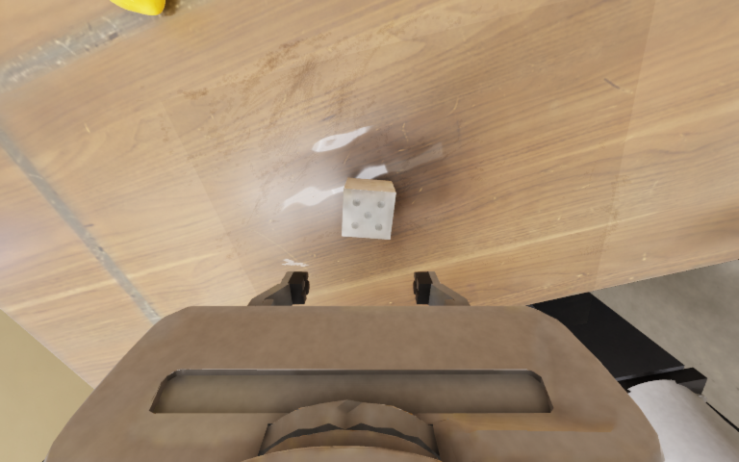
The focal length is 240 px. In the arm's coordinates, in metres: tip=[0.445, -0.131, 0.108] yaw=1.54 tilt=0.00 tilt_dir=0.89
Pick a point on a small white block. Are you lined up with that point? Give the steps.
Small white block: pixel (369, 221)
Spot straight below the gripper: (363, 231)
Gap right in the image ~ 0.006 m
Gap up in the image ~ 0.011 m
Image right, in the arm's axes = (cos(yaw), sin(yaw)) = (cos(1.54), sin(1.54)) = (0.031, 1.000)
Image up, in the arm's axes = (-sin(yaw), cos(yaw)) = (-1.000, 0.031)
Move = gap right * image right + gap up * image up = 0.006 * (0.031, 1.000) + 0.011 * (-1.000, 0.031) = (-0.011, 0.006) m
New position = tip + move = (0.445, -0.131) + (-0.011, 0.006) = (0.434, -0.125) m
Length of the move = sqrt((-0.011)**2 + 0.006**2) = 0.013 m
Lined up (within 0.02 m)? 0.013 < 0.02, so yes
